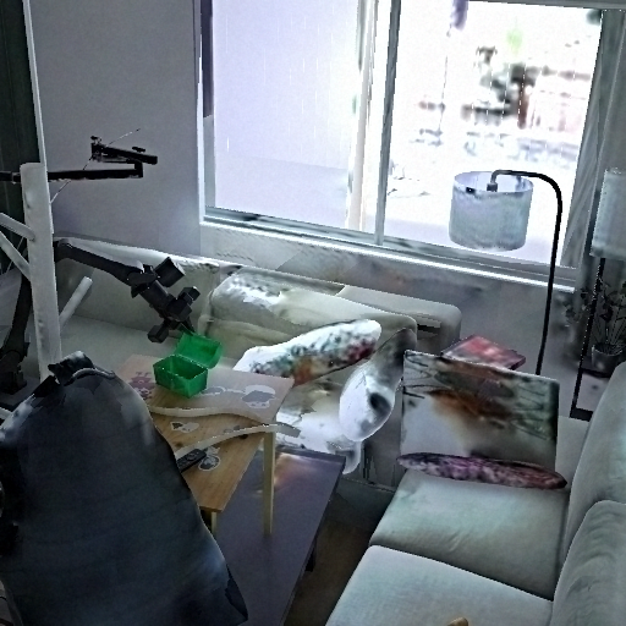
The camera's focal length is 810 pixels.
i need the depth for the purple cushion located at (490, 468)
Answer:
2.74 m.
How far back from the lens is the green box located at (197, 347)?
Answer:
2.29 m.
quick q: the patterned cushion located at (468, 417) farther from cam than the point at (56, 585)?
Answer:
Yes.
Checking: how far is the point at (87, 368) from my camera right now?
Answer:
1.37 m.
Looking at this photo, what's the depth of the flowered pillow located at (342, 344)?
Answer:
3.19 m.
